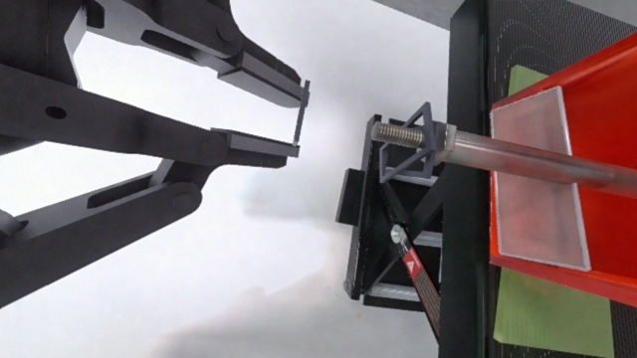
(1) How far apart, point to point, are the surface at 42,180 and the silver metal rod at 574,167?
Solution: 65.2 centimetres or so.
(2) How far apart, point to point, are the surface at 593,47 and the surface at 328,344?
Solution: 54.7 centimetres or so.
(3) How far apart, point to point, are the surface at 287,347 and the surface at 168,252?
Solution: 28.5 centimetres or so.
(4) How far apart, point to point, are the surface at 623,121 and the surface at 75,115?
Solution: 25.4 centimetres or so.
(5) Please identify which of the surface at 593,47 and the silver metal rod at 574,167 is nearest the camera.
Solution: The silver metal rod at 574,167 is in front.
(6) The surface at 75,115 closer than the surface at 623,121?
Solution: yes
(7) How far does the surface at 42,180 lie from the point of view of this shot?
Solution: The camera is 33.3 centimetres from the surface at 42,180.
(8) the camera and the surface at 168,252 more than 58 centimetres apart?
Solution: no
